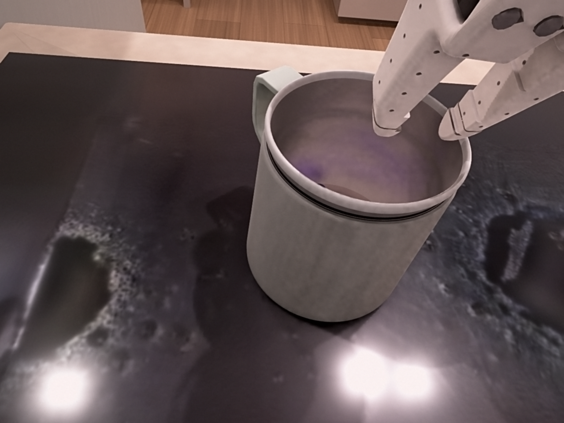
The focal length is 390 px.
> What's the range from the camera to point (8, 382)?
About 18.0 cm.
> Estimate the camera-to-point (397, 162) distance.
About 21.3 cm.
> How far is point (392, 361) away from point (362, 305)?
About 3.5 cm.
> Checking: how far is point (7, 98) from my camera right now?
About 30.2 cm.
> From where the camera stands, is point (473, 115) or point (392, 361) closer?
Point (473, 115).
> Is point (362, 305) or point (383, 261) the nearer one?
Point (383, 261).
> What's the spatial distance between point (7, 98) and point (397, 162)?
About 29.3 cm.
